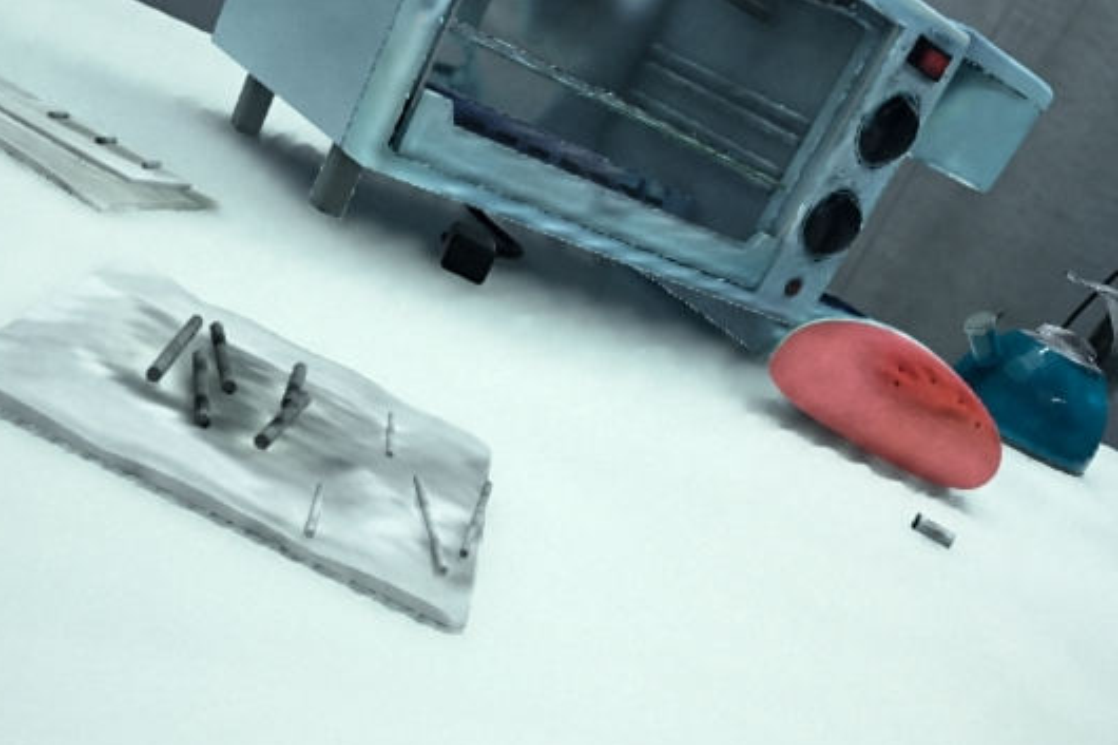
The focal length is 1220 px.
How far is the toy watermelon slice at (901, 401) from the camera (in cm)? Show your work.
Real span: about 12.3 cm
Edge pixels: (788, 333), (1001, 461)
Span in pixels = sqrt((1001 - 788)^2 + (461 - 333)^2) = 249 px
Depth = focal length * real span / span in pixels = 1220 * 12.3 / 249 = 60.3 cm
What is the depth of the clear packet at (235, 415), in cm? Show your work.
Real span: about 11.9 cm
Edge pixels: (27, 313), (482, 536)
Span in pixels = sqrt((482 - 27)^2 + (536 - 313)^2) = 507 px
Depth = focal length * real span / span in pixels = 1220 * 11.9 / 507 = 28.6 cm
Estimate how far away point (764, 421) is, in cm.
57.8
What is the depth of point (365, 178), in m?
0.682
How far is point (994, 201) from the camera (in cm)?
164.1
